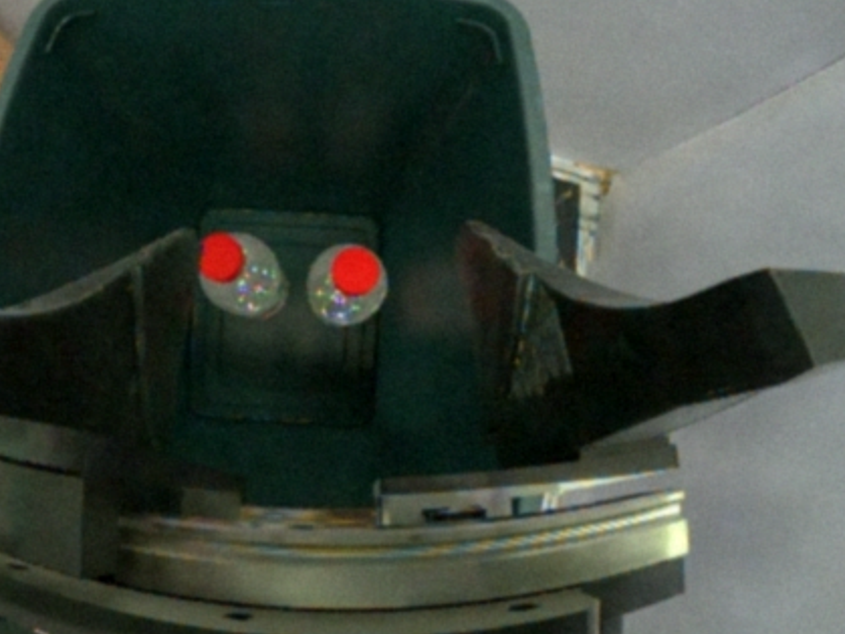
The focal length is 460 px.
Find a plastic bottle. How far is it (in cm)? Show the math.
Location: (263, 297)
Edge pixels: (225, 310), (270, 250)
Apparent size = √((270 − 225)² + (310 − 250)²) = 75 px
Physical size ≈ 5.8 cm
Depth = focal length × physical size ÷ apparent size = 460 × 5.8 ÷ 75 = 35.6 cm
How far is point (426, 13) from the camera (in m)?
0.205
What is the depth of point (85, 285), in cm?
9.0
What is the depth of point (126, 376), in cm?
10.0
